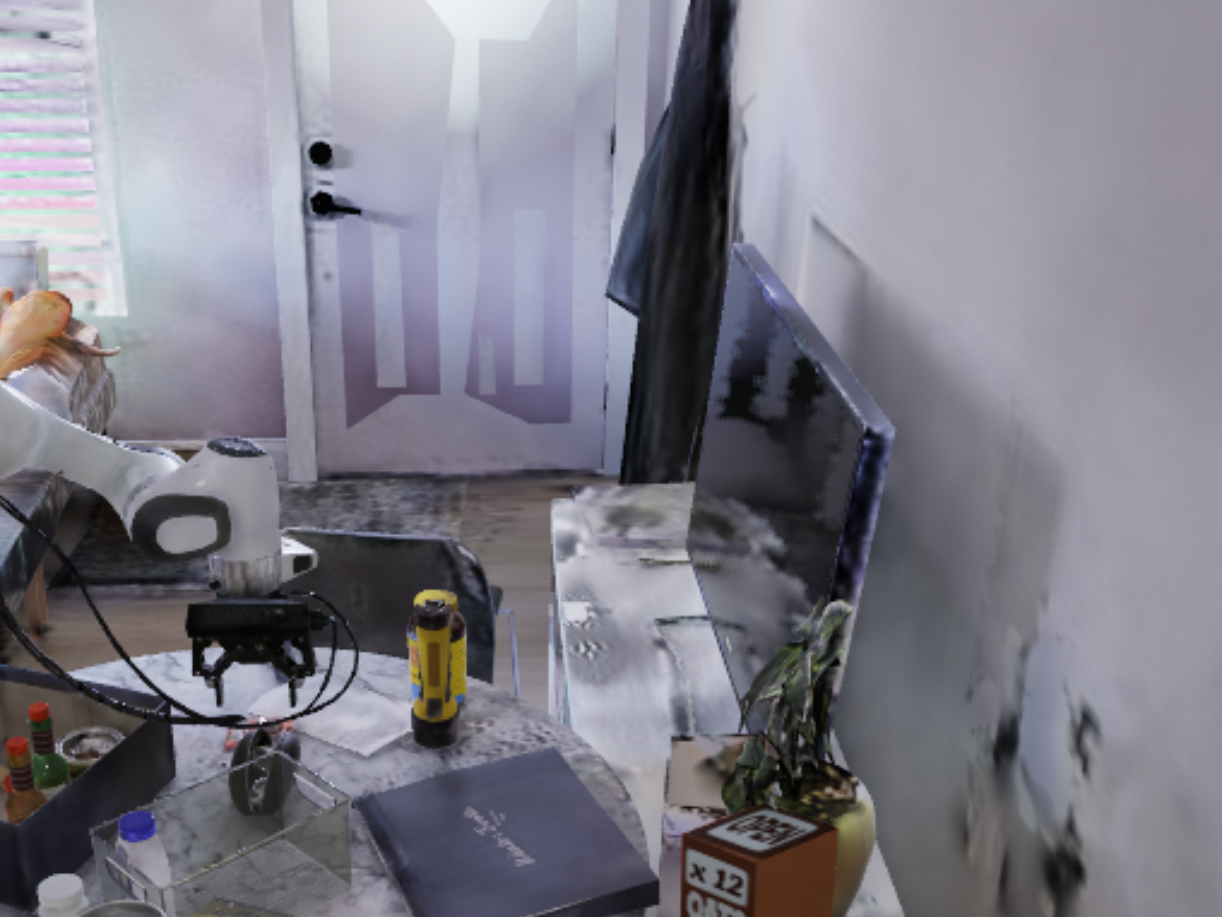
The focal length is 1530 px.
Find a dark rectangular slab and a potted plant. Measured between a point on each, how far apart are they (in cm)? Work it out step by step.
Dark rectangular slab: at (518, 877), depth: about 176.2 cm
Potted plant: at (852, 805), depth: about 176.1 cm
Offset across the image: about 39.4 cm
Depth offset = 176.2 - 176.1 = 0.1 cm
Total distance = sqrt(offset across the image^2 + depth offset^2) = sqrt(39.4^2 + 0.1^2) = 39.4 cm
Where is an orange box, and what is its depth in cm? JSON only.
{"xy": [785, 894], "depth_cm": 161.1}
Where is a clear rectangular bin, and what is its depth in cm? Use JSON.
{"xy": [229, 872], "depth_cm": 163.2}
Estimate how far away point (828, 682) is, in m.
1.95
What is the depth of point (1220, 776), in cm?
144.8
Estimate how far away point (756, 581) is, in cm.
229.6
